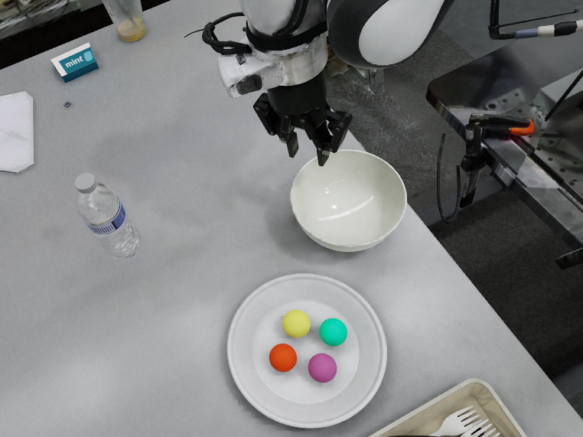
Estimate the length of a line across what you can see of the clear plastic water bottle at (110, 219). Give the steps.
True span ≈ 6.1 cm
Opposite edges: (91, 232), (126, 210)
Span in the image = √((126 − 91)² + (232 − 210)²) = 41 px
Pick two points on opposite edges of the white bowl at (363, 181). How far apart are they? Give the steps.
True span ≈ 17.0 cm
Opposite edges: (309, 160), (386, 237)
Span in the image = √((386 − 309)² + (237 − 160)²) = 109 px
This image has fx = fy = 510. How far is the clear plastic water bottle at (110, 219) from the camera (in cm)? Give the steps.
Distance = focal length × true span ÷ span in the image = 510 × 6.1 ÷ 41 = 75.9 cm
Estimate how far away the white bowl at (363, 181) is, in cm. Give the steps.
Distance = focal length × true span ÷ span in the image = 510 × 17.0 ÷ 109 = 79.5 cm
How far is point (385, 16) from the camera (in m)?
0.438
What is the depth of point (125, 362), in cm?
77.2
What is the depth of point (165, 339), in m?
0.782
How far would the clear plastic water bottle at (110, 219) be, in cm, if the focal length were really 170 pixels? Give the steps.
Distance = focal length × true span ÷ span in the image = 170 × 6.1 ÷ 41 = 25.3 cm
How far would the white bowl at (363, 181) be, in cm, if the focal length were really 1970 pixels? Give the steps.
Distance = focal length × true span ÷ span in the image = 1970 × 17.0 ÷ 109 = 307.2 cm
